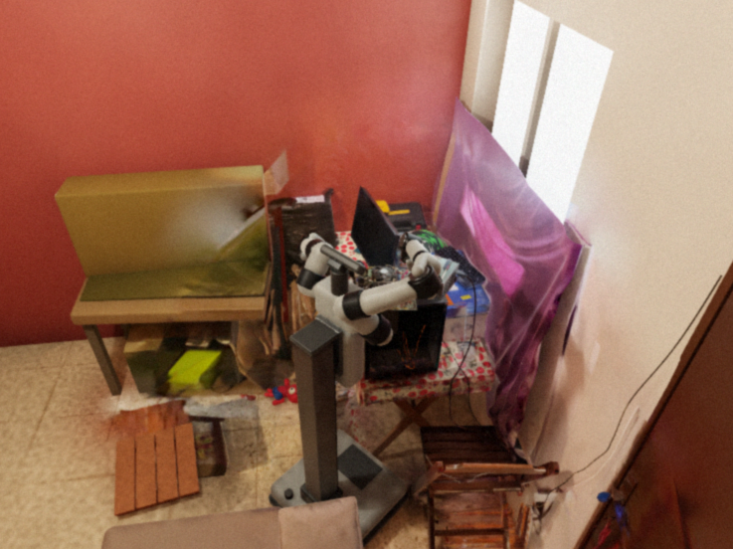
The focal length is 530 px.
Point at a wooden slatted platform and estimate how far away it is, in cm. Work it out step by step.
Position in the image: (145, 465)
Endpoints: (115, 479), (195, 459)
Size in pixels = √((195 - 115)² + (479 - 459)²) = 82 px
Physical size ≈ 39.3 cm
Depth = focal length · physical size / size in pixels = 530 · 39.3 / 82 = 254.0 cm
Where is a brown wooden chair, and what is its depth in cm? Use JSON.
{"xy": [471, 461], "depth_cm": 228.0}
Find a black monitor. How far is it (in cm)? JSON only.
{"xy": [373, 229], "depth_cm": 245.5}
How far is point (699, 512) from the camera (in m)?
1.286
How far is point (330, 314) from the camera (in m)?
1.796
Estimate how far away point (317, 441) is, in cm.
200.6
